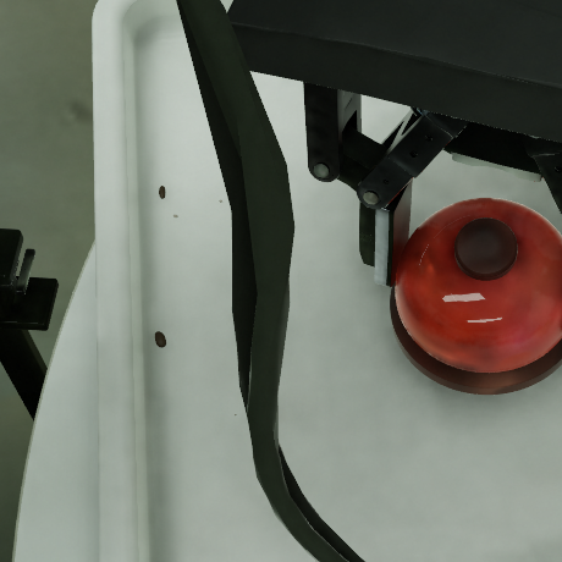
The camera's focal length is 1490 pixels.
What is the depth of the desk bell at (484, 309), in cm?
52.9
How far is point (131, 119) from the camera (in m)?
0.607
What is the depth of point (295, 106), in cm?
63.2
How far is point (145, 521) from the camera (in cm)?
51.4
